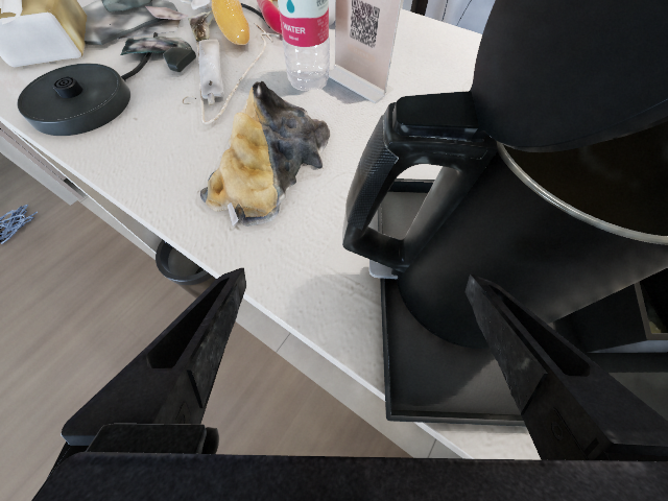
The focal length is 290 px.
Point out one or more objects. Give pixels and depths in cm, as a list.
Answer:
- clear water bottle [306, 75]: 40.2 cm
- wrapper [201, 19]: 49.7 cm
- table sign [376, 25]: 35.9 cm

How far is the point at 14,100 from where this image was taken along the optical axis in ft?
1.354

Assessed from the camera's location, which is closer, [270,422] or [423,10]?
[270,422]

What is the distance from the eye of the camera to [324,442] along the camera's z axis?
928mm

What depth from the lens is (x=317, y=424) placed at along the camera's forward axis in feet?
3.120

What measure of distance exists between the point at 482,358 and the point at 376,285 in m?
0.111

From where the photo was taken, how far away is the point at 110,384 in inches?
2.60

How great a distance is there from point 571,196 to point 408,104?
17.0 cm

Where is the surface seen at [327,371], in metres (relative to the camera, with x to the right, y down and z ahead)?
(-0.024, 0.431, 1.028)

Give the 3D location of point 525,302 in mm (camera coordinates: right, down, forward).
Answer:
(108, 29, 162)

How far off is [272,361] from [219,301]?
103.5 centimetres

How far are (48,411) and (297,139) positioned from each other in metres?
1.293

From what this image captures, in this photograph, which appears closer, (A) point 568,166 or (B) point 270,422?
(A) point 568,166

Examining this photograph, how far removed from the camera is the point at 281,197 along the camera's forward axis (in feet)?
1.068

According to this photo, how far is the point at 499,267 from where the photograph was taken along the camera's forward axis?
0.153 m

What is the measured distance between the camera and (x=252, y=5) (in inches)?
21.64

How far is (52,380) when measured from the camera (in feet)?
3.300

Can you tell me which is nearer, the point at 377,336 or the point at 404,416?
the point at 404,416
